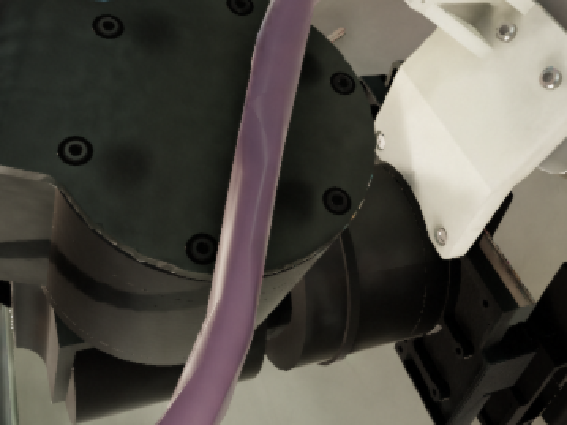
Depth estimate for the spot at (165,288), please. Measure in mm. -> about 121 mm
Depth estimate for the spot at (101,8), please. Measure in mm. -> about 128 mm
Depth estimate for the spot at (498,400), please. Measure in mm. -> about 235 mm
